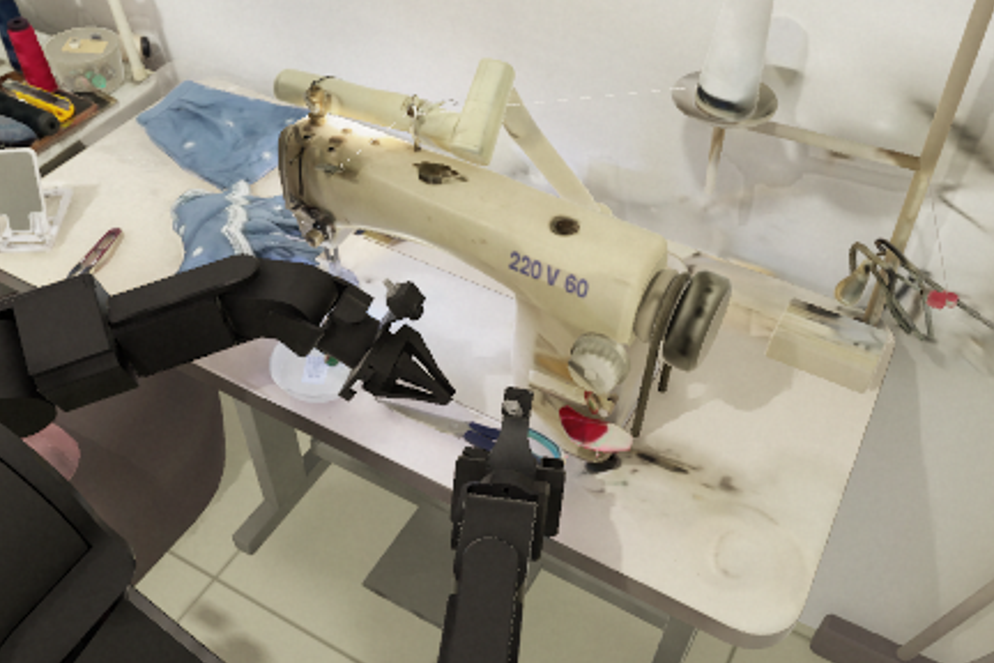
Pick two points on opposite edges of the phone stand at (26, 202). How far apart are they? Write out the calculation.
Physical span ≈ 13.0 cm
Edge pixels: (23, 147), (29, 253)
Apparent span = √((29 − 23)² + (253 − 147)²) = 106 px
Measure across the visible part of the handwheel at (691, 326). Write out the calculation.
Physical span ≈ 9.6 cm
Edge pixels: (675, 367), (714, 271)
Apparent span = √((714 − 675)² + (367 − 271)²) = 104 px
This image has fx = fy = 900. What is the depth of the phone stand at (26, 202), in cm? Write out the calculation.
Depth = focal length × physical span ÷ apparent span = 900 × 13.0 ÷ 106 = 110.4 cm
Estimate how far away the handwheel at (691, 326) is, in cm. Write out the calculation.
Depth = focal length × physical span ÷ apparent span = 900 × 9.6 ÷ 104 = 83.1 cm
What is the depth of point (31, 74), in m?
1.348
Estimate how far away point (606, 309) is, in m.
0.846
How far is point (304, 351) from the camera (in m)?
0.889
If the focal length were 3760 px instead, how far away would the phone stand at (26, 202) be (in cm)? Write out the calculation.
Depth = focal length × physical span ÷ apparent span = 3760 × 13.0 ÷ 106 = 461.1 cm
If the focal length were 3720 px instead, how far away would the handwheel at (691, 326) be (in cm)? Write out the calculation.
Depth = focal length × physical span ÷ apparent span = 3720 × 9.6 ÷ 104 = 343.4 cm
